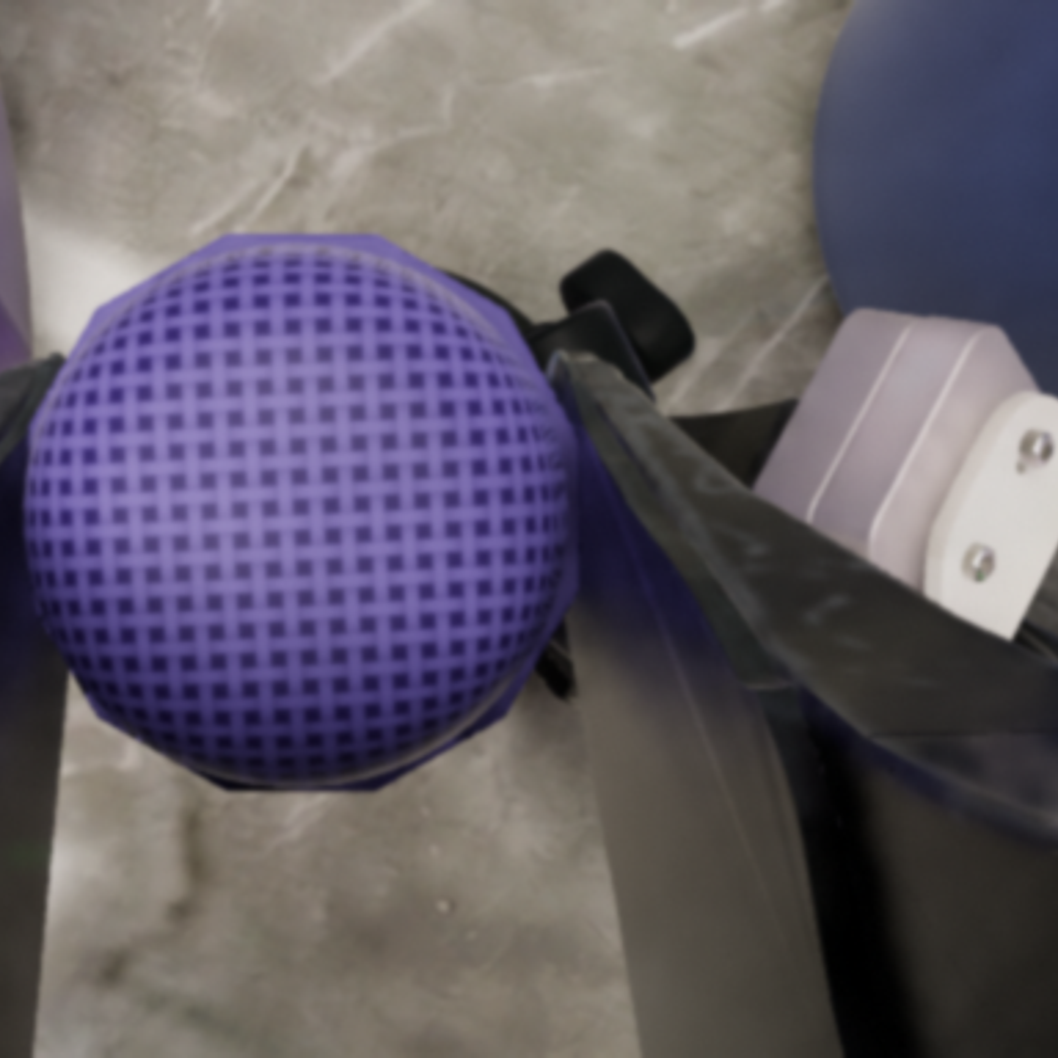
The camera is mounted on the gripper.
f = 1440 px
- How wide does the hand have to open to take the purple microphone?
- Roughly 4.2 cm.
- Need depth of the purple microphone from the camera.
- 10.1 cm from the camera.
